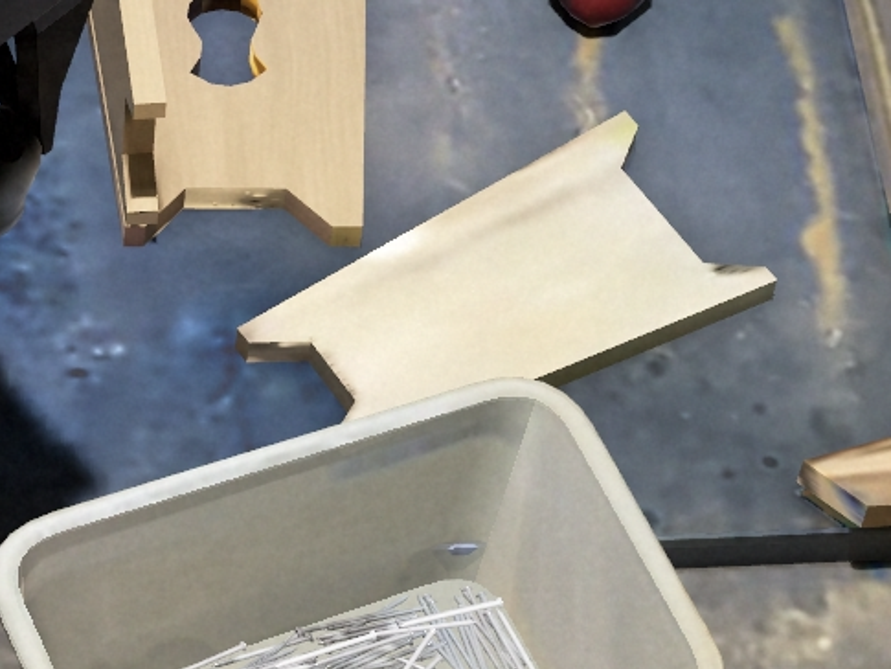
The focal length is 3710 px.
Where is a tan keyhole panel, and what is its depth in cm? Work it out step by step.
Location: (162, 96)
Edge pixels: (103, 123), (363, 123)
Apparent size = 363 - 103 = 260 px
Actual size ~ 8.4 cm
Depth = focal length * actual size / apparent size = 3710 * 8.4 / 260 = 119.9 cm
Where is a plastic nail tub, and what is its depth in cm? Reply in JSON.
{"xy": [594, 574], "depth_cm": 105.8}
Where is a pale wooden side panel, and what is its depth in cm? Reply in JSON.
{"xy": [535, 239], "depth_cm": 116.5}
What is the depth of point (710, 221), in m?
1.19
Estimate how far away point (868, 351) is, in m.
1.16
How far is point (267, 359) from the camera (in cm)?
113.7
